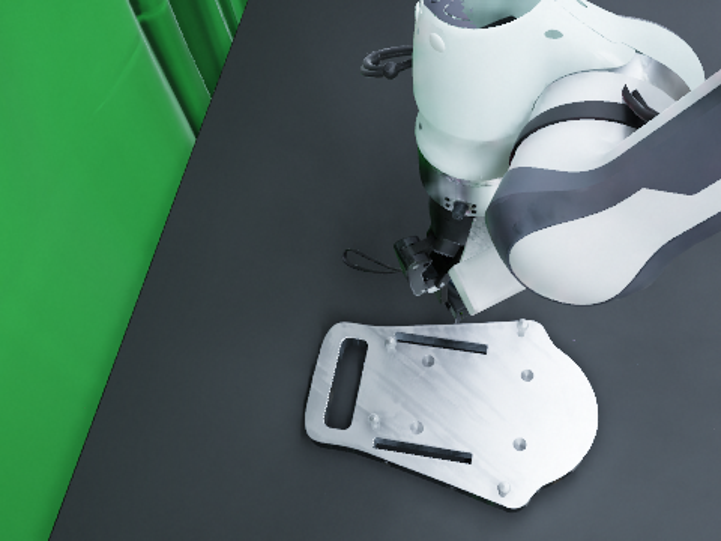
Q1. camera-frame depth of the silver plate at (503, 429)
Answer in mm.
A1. approx. 726 millimeters

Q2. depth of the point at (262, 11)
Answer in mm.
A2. approx. 1056 millimeters

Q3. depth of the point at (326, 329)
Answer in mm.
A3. approx. 819 millimeters

